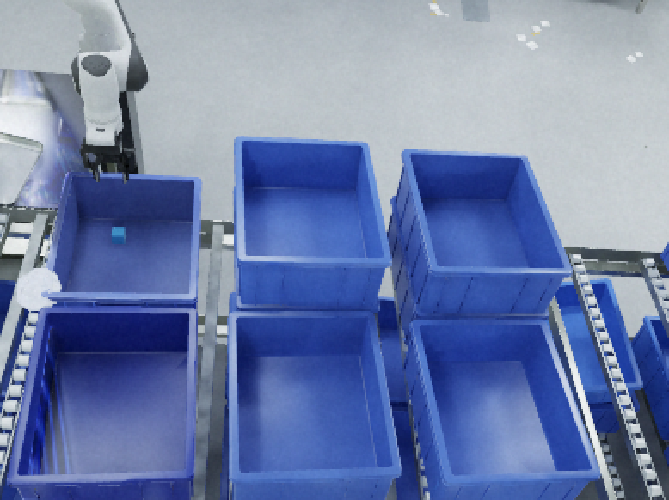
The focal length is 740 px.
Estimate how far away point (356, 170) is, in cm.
210.6
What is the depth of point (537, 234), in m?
2.004
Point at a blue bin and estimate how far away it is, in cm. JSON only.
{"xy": [128, 377], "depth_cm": 185.9}
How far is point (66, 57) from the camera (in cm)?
350.1
